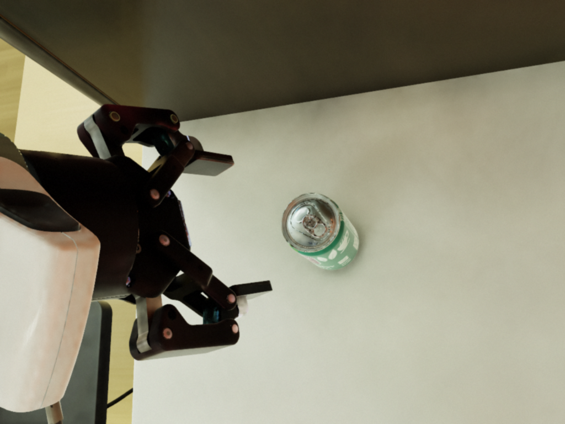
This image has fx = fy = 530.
From where the camera is, is the can located at <315, 240> the more distant one compared to point <334, 147>?
=> no
From where this photo was taken, how far away is point <495, 164> in cm? Leave out the unit.
=> 53.8
Next, the distance between point <239, 72> and the can located at <315, 240>. (Unit: cm) Leave out the unit.
=> 20.1
Checking: how far is point <197, 4> from my camera right now in cm? Leave out the unit.
=> 44.2
Say which is nearer to the lens: point <391, 22> or point <239, 72>.
=> point <391, 22>
Please verify whether the lens is less than 90 centimeters from point <484, 296>.
=> yes
What distance is point <399, 320> from the camera at in cm? Leave out the unit.
=> 52.7
